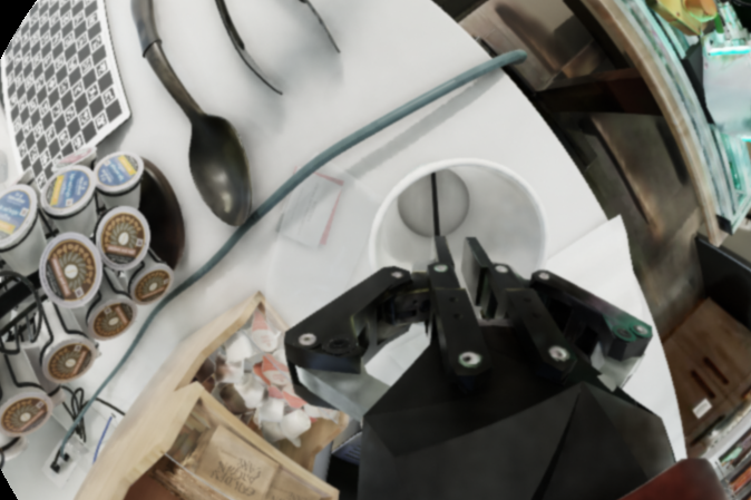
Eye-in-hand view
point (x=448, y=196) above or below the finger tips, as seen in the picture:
Above
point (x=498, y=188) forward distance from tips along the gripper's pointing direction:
0.7 centimetres
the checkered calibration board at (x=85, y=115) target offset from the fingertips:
36.6 centimetres to the left, 13.5 centimetres up and 7.7 centimetres forward
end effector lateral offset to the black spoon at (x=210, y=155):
19.7 centimetres to the left
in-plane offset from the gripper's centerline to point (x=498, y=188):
2.6 centimetres to the right and 3.6 centimetres up
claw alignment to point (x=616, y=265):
20.3 centimetres to the right and 5.3 centimetres down
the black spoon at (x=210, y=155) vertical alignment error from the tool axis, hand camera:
5.7 centimetres up
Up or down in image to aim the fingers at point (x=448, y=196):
Up
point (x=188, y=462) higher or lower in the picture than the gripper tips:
Lower
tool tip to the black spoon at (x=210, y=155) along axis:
9.1 centimetres
